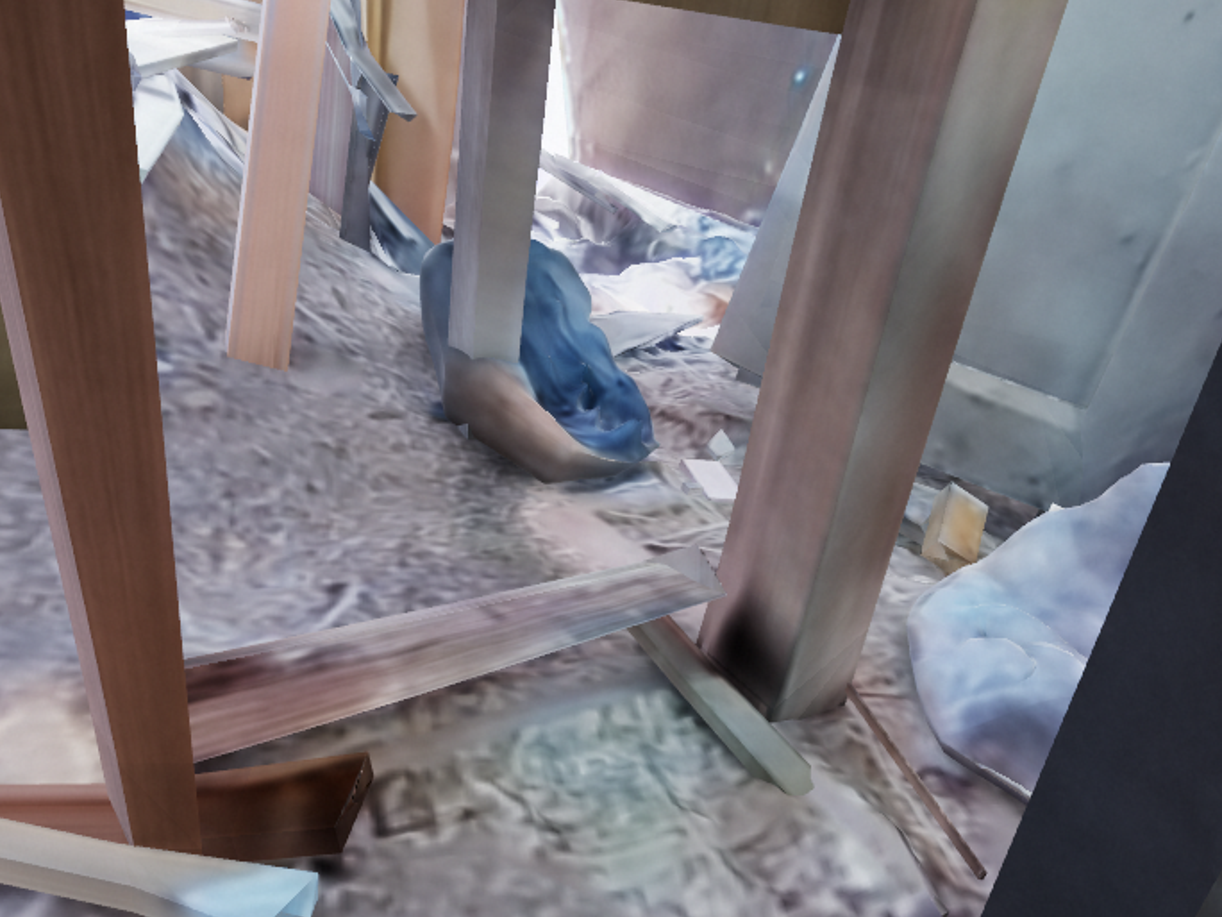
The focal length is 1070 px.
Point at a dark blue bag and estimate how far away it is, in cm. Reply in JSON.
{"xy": [569, 392], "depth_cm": 75.7}
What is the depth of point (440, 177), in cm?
105.2
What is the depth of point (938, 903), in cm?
41.8
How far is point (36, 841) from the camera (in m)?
0.357
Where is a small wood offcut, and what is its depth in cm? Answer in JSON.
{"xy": [967, 519], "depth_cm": 69.1}
